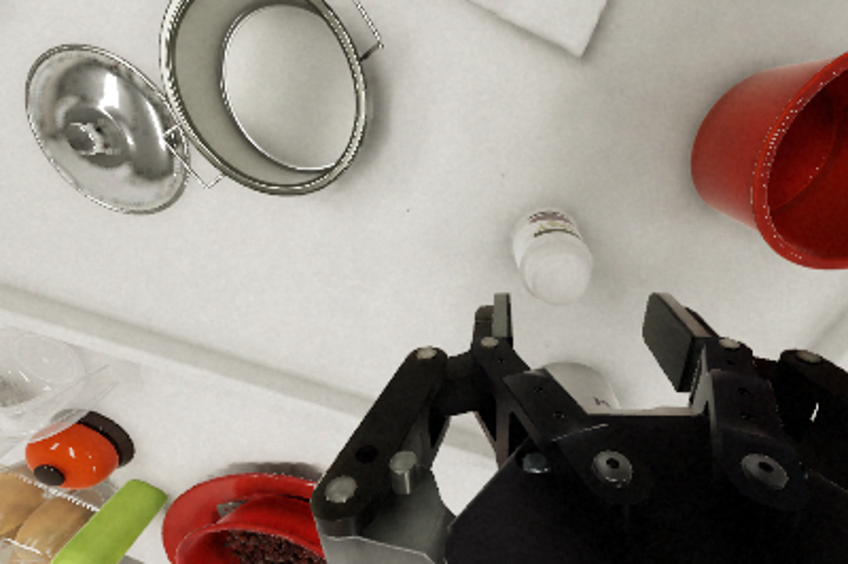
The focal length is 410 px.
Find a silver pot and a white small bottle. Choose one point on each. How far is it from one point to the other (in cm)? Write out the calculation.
Silver pot: at (234, 39), depth ~ 22.0 cm
White small bottle: at (556, 240), depth ~ 21.2 cm
Difference in the image plane ~ 20.4 cm
Depth difference = 22.0 - 21.2 = 0.8 cm
Straight-line distance = sqrt(difference in the image plane**2 + depth difference**2) = sqrt(20.4**2 + 0.8**2) = 20.4 cm
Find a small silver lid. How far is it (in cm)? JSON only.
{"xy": [109, 134], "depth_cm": 23.5}
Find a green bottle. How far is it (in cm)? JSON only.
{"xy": [94, 548], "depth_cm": 33.9}
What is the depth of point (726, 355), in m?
0.116
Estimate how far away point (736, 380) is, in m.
0.098
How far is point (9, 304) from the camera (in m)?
0.283
